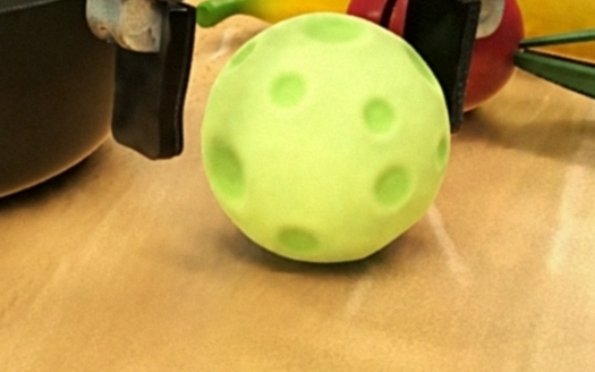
Let me know the depth of the light green cratered ball located at (334, 121). -> 34.4 cm
Let me know the depth of the point at (91, 93). -> 41.1 cm
Let me know the depth of the point at (320, 267). -> 37.7 cm
